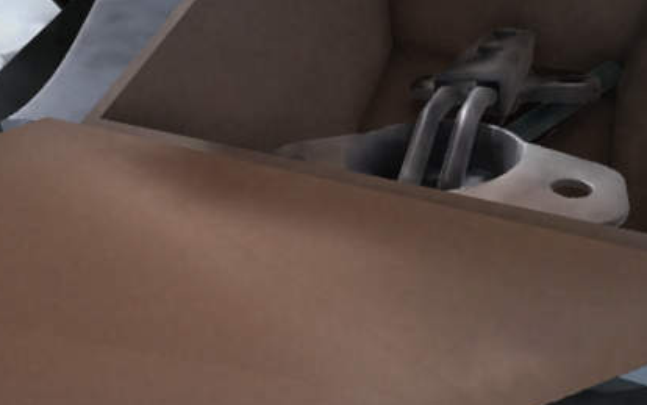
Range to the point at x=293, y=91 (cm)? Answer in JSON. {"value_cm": 10.0}
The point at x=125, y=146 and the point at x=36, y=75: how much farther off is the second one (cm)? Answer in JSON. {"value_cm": 16.3}
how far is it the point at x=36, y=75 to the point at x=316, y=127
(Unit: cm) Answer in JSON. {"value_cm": 16.9}
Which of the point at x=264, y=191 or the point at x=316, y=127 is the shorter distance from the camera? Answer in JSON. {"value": "point at x=264, y=191"}
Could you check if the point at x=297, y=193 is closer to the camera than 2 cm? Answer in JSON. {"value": false}
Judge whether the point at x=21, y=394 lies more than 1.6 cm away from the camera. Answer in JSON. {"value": true}
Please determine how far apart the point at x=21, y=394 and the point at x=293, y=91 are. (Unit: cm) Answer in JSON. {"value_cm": 7.9}
